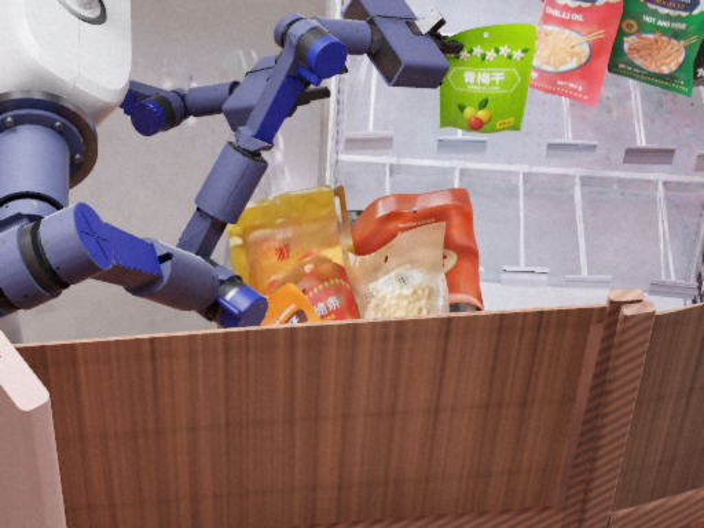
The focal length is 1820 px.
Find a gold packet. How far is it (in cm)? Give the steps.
Position in the image: (340, 205)
Endpoints: (336, 187), (348, 251)
Span in the image = √((348 − 336)² + (251 − 187)²) = 65 px
Actual span ≈ 10.2 cm
Depth = focal length × actual span / span in the image = 1820 × 10.2 / 65 = 285.6 cm
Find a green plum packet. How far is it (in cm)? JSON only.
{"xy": [483, 65], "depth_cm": 259.5}
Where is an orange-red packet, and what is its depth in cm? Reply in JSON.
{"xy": [393, 208], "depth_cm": 273.7}
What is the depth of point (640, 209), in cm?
341.8
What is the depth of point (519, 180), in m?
3.336
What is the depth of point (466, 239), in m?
2.772
